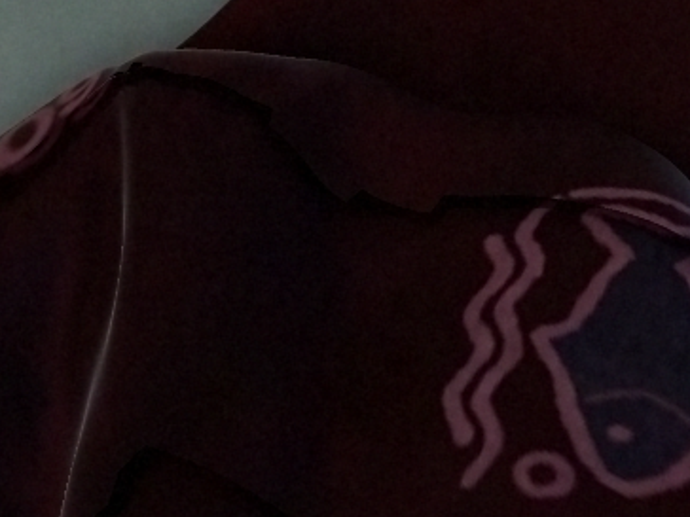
what's the real distance point (190, 165) to point (480, 184)
Report lengths in inches. Digits only.

1.9

Checking: how far is point (190, 165) from my camera right now? Report lengths in inches. Digits only.

3.5

what is distance of point (184, 298) to the camera
Report lengths in inches. Digits only.

3.1

please estimate depth for point (378, 506)
Report lengths in inches. Digits only.

2.7

Which one is more distant from the lens: point (480, 184) or point (372, 474)?

point (480, 184)

Work out how far point (582, 419) is from the camera's viewpoint. Report lengths in inches. Digits only.

2.7

Depth estimate for point (628, 288), please. Report lengths in inches. Digits only.

3.1

